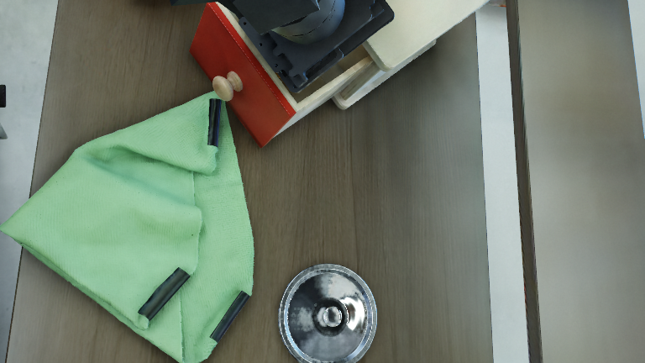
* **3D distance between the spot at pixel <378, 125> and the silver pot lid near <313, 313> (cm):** 20.7
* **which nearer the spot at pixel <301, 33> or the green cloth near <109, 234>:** spot at pixel <301, 33>
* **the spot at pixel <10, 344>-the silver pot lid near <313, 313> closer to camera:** spot at pixel <10, 344>
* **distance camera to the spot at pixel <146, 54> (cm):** 52.9
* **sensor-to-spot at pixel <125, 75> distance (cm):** 51.8
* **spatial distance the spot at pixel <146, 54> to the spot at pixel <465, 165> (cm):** 35.1
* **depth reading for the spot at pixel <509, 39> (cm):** 54.1
